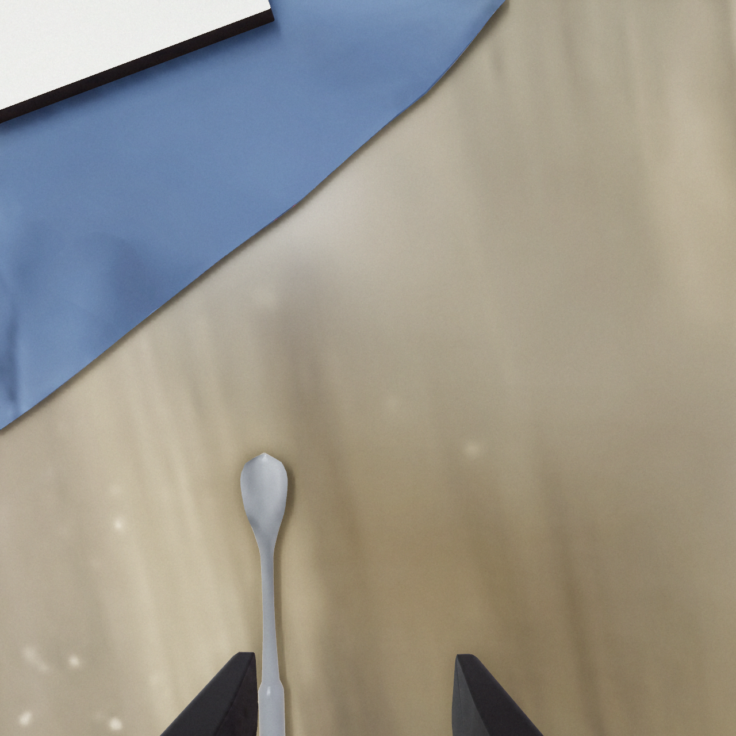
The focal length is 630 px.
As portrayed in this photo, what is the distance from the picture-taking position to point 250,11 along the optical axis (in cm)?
11.6

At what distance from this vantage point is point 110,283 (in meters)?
0.126

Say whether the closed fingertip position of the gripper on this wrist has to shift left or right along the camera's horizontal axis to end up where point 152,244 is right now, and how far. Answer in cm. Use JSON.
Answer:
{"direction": "left", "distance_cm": 4.1}

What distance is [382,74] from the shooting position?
0.122 m

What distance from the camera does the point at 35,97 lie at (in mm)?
117

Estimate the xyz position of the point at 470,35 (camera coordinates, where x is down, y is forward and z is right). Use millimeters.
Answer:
(-64, 121, 20)

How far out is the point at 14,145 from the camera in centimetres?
12.3

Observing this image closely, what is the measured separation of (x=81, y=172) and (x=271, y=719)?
11.6 cm

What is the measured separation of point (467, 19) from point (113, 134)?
0.071 meters

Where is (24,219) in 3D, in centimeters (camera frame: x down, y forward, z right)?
(-2.9, 12.5, -6.8)

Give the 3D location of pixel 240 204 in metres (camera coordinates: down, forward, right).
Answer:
(-0.032, 0.124, -0.025)

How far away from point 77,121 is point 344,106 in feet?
0.170

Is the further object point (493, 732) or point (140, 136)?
point (140, 136)

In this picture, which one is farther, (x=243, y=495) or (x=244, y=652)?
(x=243, y=495)

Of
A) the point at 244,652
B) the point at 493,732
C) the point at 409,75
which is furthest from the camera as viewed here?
the point at 409,75

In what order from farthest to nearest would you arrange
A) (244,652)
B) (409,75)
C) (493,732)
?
(409,75) → (244,652) → (493,732)

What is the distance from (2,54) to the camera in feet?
0.381

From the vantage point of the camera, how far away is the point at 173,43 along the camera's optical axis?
0.116 meters

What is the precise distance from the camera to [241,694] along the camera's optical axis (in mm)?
90

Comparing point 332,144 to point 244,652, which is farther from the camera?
point 332,144

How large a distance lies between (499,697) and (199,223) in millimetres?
97

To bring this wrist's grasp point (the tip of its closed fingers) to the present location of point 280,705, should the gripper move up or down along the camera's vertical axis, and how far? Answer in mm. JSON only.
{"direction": "down", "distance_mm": 18}

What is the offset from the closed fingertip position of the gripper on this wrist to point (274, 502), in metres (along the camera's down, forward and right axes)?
(-0.025, 0.024, -0.017)

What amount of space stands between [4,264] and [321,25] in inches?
3.05

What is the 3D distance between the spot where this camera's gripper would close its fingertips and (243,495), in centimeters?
4.2

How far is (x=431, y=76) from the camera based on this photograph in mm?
122
